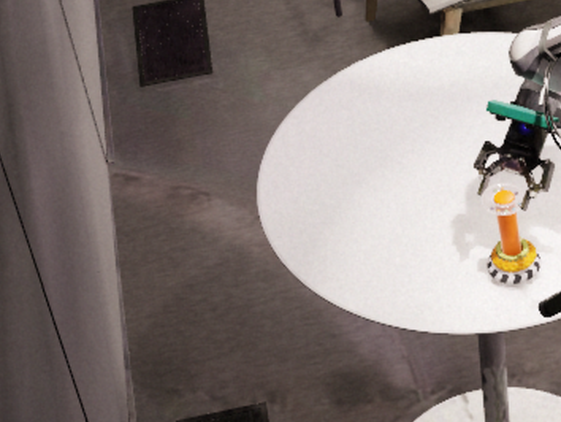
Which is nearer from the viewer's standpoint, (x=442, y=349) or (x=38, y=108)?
(x=38, y=108)

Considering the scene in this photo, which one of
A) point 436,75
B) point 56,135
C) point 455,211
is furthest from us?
point 56,135

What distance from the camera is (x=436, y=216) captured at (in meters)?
3.854

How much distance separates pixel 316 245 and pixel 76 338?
0.692 meters

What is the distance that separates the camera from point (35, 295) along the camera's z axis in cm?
369.5

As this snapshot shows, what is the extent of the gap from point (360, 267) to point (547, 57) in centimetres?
62.0

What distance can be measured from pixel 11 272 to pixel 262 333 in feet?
5.791

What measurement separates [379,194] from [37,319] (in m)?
0.766

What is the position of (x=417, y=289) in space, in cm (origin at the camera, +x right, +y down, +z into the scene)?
(27.0, 15.5, 371.4)

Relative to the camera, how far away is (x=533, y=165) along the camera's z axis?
11.727 ft

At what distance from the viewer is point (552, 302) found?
305.7cm

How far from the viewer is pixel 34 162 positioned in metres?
4.075

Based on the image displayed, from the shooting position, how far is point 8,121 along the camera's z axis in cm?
381.2

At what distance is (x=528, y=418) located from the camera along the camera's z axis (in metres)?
4.796

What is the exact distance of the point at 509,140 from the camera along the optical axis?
11.753 feet

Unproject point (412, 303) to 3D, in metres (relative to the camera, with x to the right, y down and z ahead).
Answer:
(0.259, 0.181, 3.688)
